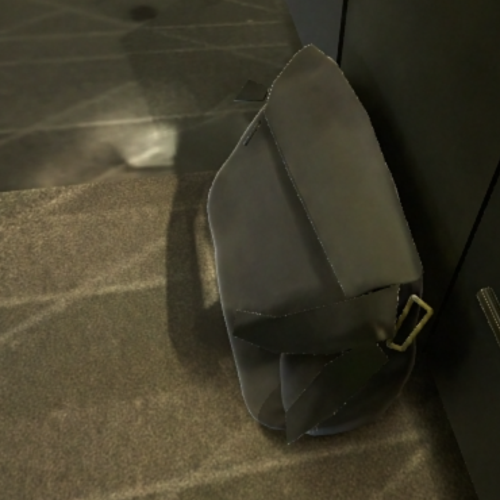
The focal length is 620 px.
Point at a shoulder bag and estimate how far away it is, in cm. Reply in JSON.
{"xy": [289, 299], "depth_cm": 65.5}
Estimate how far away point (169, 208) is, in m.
0.919
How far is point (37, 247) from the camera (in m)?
0.854
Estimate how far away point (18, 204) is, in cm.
90.1
